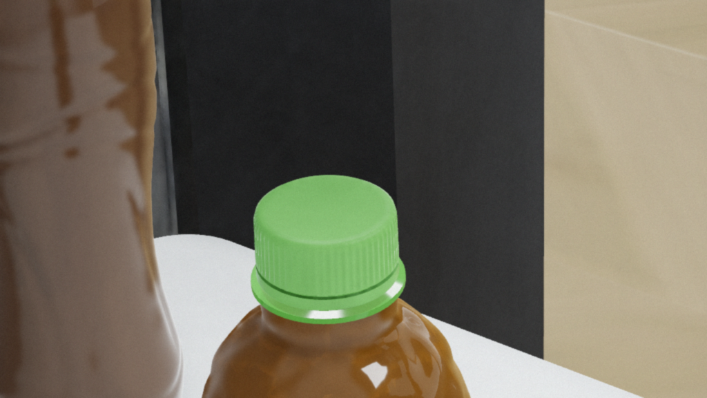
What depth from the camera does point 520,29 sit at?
139.5 centimetres

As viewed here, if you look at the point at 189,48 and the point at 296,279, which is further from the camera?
the point at 189,48

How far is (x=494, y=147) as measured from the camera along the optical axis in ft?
4.623

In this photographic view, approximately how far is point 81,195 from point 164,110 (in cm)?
76.1

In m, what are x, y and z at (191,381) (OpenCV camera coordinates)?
(-0.054, 0.061, 0.860)

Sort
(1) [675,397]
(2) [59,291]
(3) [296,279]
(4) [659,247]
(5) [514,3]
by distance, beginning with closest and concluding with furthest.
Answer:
(3) [296,279] < (2) [59,291] < (5) [514,3] < (1) [675,397] < (4) [659,247]

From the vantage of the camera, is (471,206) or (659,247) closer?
(471,206)

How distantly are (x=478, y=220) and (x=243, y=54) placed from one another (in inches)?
6.46

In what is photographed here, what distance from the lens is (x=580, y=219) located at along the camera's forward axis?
2.333 meters

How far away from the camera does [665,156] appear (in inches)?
95.43

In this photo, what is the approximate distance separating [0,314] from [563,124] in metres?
1.718

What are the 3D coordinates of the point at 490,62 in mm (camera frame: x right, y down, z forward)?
(73, -73, 1379)

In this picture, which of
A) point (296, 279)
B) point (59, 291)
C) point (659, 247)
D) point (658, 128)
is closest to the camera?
point (296, 279)

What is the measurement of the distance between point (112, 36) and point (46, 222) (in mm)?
64

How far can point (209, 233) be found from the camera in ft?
4.743

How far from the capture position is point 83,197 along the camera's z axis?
765 millimetres

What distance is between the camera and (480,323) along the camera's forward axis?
4.770 ft

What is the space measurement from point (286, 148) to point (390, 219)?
850mm

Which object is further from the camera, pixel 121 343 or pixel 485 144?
pixel 485 144

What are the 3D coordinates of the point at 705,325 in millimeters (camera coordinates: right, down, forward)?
(298, 107, 2179)

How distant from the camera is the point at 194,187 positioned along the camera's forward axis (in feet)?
5.110

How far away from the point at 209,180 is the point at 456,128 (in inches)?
5.83

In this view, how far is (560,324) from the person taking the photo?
2188mm
